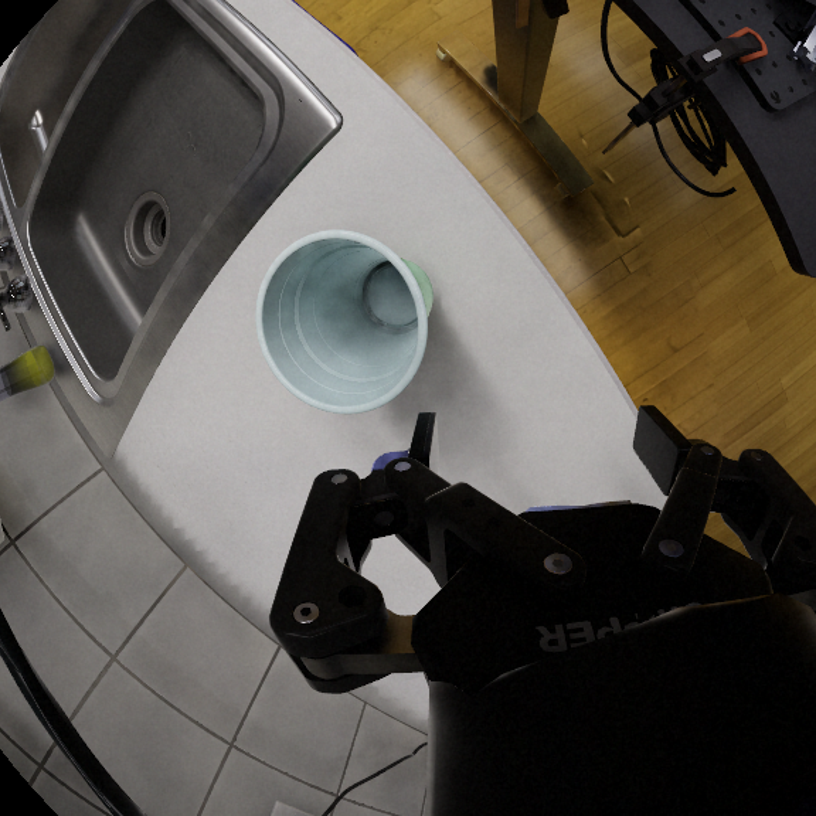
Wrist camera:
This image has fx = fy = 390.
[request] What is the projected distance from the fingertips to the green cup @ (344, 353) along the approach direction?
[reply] 8.2 cm
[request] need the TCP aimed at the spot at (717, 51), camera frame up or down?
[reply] up
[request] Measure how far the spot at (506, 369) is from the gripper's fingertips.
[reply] 13.5 cm
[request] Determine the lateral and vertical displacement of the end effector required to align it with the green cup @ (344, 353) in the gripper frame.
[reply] left: 10.7 cm, up: 0.5 cm
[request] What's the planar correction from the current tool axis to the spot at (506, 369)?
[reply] right: 0.2 cm, down: 2.3 cm
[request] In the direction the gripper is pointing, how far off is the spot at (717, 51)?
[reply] 8.5 cm
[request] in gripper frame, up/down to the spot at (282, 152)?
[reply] up: 15.7 cm
